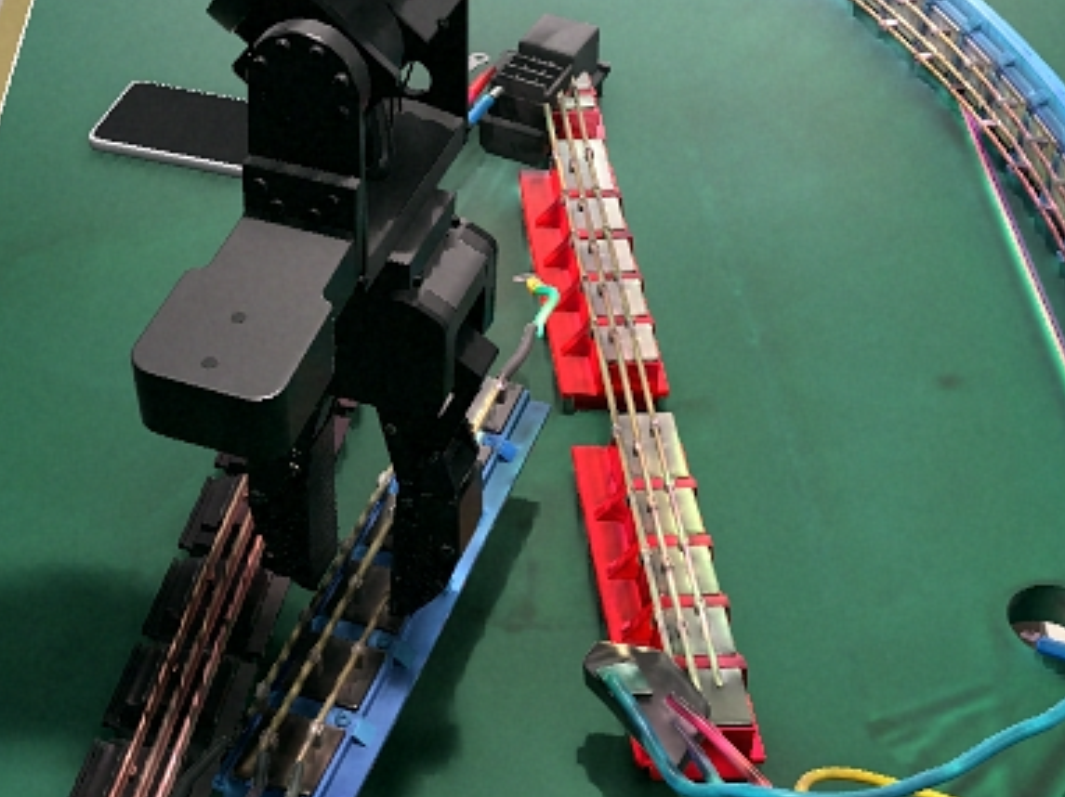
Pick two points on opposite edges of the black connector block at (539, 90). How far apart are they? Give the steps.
Real size ≈ 10.1 cm
Opposite edges: (485, 150), (596, 28)
Apparent size = sqrt((596 - 485)^2 + (150 - 28)^2) = 165 px
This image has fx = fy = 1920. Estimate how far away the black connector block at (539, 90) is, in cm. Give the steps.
Depth = focal length * real size / apparent size = 1920 * 10.1 / 165 = 117.5 cm
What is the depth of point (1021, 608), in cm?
88.0
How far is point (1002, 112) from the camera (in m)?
1.133
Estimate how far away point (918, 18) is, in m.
1.212
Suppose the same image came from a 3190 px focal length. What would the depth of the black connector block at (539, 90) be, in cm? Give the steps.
Depth = focal length * real size / apparent size = 3190 * 10.1 / 165 = 195.3 cm
